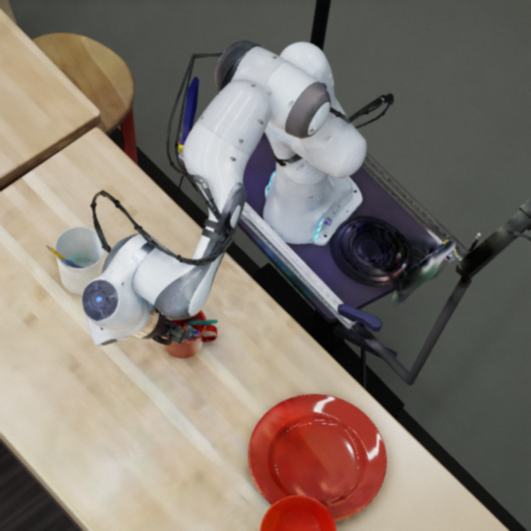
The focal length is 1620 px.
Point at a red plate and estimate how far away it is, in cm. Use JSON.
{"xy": [314, 462], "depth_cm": 309.4}
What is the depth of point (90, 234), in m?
3.206
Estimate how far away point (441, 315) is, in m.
3.092
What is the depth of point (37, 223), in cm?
332.6
